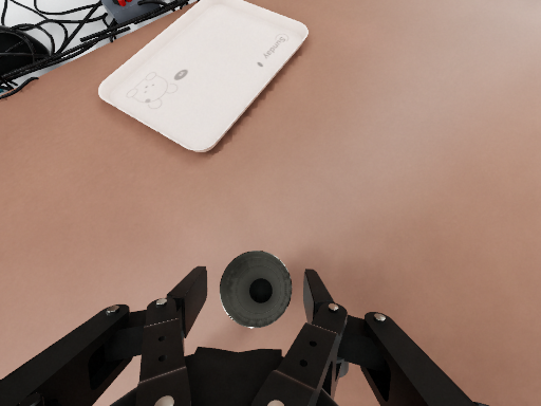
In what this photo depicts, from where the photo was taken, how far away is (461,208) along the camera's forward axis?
28.6cm

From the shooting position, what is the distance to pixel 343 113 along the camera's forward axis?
1.131 ft

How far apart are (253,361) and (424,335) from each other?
0.24 metres

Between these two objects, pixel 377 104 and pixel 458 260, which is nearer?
pixel 458 260

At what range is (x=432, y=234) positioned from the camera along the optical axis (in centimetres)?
27.5

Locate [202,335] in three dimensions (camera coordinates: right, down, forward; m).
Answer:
(-0.072, 0.140, 0.240)

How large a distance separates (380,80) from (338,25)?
0.486 feet

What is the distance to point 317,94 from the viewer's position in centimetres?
35.9

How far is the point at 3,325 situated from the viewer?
24.7 cm

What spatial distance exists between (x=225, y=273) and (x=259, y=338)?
130mm

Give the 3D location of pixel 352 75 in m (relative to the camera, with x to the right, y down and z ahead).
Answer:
(0.134, -0.208, 0.373)

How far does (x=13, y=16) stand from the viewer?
457 millimetres

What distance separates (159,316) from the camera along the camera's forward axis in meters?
0.10

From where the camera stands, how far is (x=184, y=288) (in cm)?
12.2

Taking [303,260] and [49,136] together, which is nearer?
[303,260]

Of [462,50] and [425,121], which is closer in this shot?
[425,121]

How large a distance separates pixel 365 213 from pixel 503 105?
289 mm
